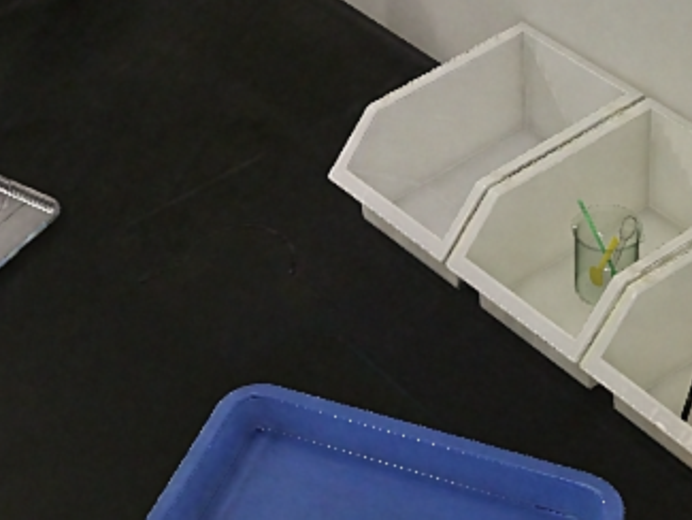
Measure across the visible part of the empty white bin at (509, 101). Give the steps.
Real span ≈ 24.0 cm
Opposite edges: (383, 231), (561, 44)
Apparent span = √((561 - 383)² + (231 - 44)²) = 258 px
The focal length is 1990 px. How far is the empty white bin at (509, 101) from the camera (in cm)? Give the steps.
Distance = focal length × real span / apparent span = 1990 × 24.0 / 258 = 185.1 cm
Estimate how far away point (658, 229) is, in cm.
179.8
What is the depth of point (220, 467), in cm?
163.5
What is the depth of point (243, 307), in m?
1.80
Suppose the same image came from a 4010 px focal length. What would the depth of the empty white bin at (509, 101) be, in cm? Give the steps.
Distance = focal length × real span / apparent span = 4010 × 24.0 / 258 = 373.0 cm
